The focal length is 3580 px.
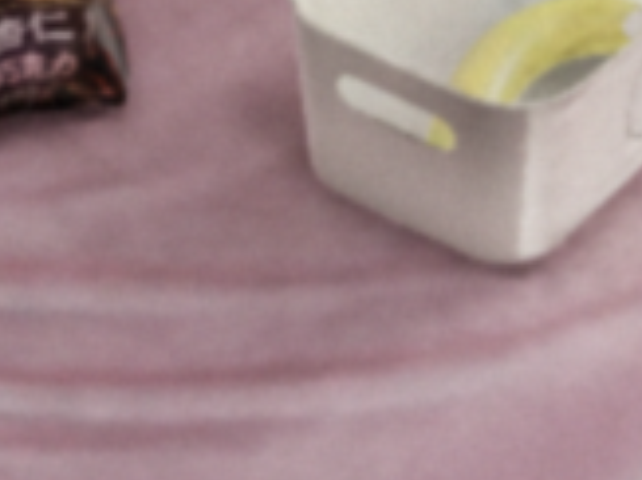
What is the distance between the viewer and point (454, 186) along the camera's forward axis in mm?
1717

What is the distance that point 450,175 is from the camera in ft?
5.62

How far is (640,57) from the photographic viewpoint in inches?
67.68

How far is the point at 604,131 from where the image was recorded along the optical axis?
1728mm

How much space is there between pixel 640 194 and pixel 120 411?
298mm

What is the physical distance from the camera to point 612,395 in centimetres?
167.7

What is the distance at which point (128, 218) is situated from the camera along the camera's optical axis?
1774mm

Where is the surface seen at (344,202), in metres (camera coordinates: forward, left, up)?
(1.783, -0.012, 0.019)

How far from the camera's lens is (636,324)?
1715 millimetres

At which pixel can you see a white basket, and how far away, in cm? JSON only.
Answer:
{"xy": [490, 190], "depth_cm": 170.5}

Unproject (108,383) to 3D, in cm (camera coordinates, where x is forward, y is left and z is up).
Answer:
(168.1, 9.9, -6.7)

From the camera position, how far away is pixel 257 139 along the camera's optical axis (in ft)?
5.97

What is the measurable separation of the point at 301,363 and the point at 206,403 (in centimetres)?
5.3
